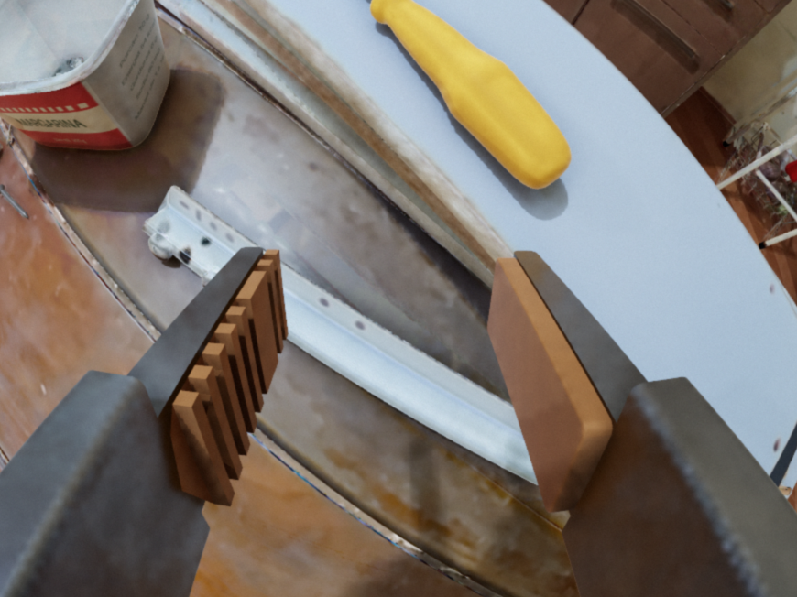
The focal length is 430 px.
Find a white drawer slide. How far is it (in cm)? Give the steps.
Pixel: (397, 373)
Edge pixels: (389, 404), (422, 351)
Size in the image = sqrt((422 - 389)^2 + (404 - 351)^2) = 62 px
Physical size: about 2.8 cm
Distance = focal length * physical size / size in the image = 430 * 2.8 / 62 = 19.4 cm
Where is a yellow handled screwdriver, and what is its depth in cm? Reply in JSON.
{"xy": [511, 115], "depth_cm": 11.8}
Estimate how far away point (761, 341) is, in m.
0.134
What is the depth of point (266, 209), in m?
0.208
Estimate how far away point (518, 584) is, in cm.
16.9
